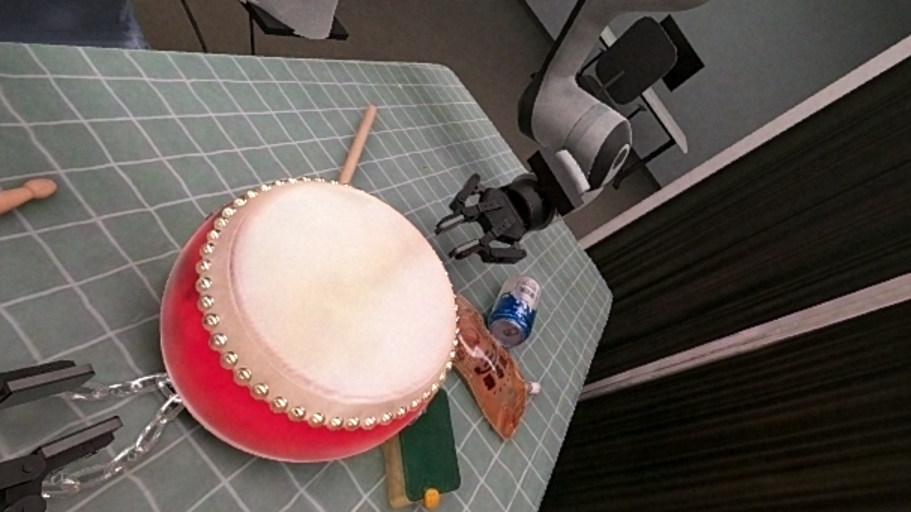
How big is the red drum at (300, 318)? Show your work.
Actual span ≈ 20.7 cm
Edge pixels: (183, 249), (432, 397)
Span in pixels = √((432 − 183)² + (397 − 249)²) = 290 px
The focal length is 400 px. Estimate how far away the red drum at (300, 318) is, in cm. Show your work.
Depth = focal length × actual span ÷ span in pixels = 400 × 20.7 ÷ 290 = 28.6 cm
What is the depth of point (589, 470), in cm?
100.1
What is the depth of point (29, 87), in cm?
34.4
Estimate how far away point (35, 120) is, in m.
0.336
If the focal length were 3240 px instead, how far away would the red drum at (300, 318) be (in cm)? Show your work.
Depth = focal length × actual span ÷ span in pixels = 3240 × 20.7 ÷ 290 = 231.3 cm
